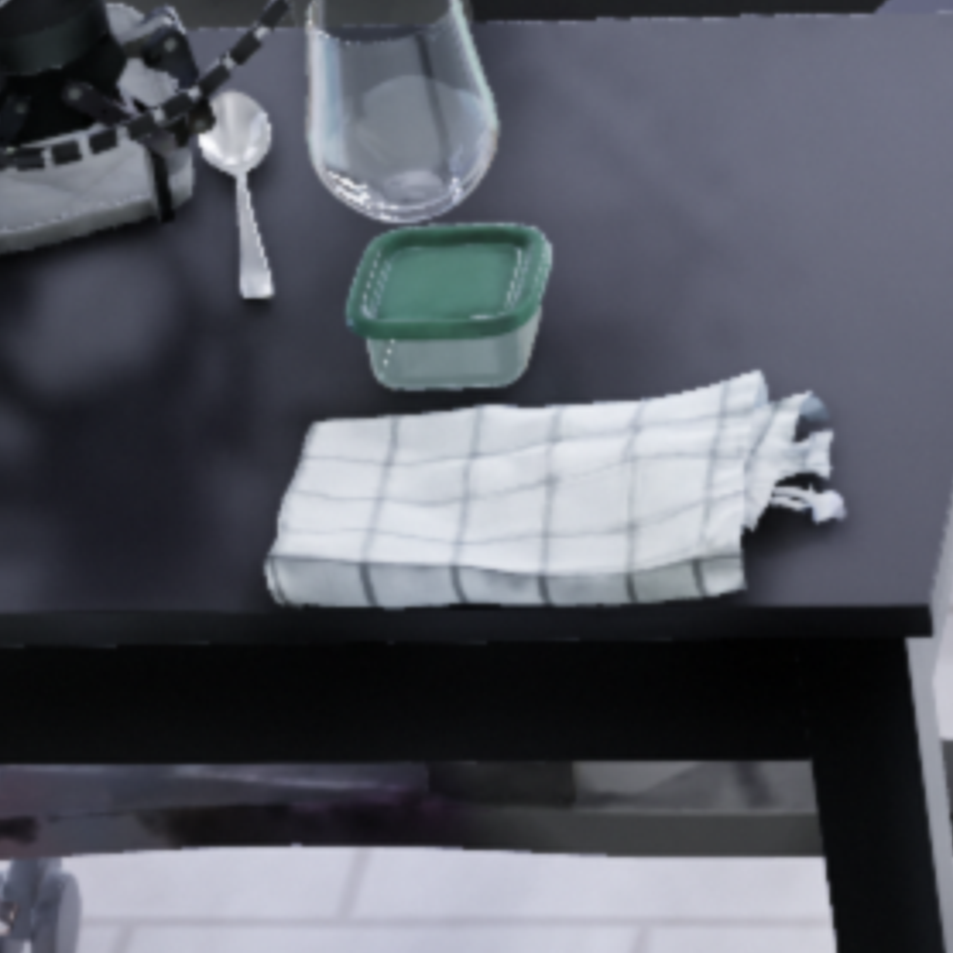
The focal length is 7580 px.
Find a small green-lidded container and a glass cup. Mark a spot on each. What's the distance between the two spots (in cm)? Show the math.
Small green-lidded container: at (467, 368), depth ≈ 345.1 cm
Glass cup: at (426, 77), depth ≈ 353.1 cm
Difference in the image plane ≈ 13.7 cm
Depth difference = 353.1 - 345.1 = 8.0 cm
Total distance = sqrt(difference in the image plane^2 + depth difference^2) = sqrt(13.7^2 + 8.0^2) = 15.9 cm
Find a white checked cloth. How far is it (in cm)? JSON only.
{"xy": [375, 488], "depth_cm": 337.7}
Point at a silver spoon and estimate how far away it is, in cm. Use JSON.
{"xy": [245, 135], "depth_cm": 366.4}
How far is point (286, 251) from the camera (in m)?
3.580
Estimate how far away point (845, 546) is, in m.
3.322
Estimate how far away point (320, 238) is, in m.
3.587
